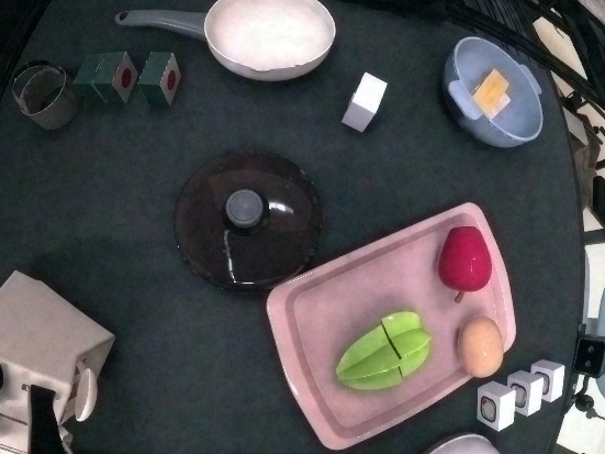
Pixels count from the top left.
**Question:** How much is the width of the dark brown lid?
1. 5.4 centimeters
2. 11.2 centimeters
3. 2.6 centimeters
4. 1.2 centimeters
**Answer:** 2.

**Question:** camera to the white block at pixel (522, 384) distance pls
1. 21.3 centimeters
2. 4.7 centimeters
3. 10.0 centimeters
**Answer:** 1.

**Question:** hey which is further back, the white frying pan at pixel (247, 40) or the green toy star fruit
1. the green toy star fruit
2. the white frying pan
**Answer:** 2.

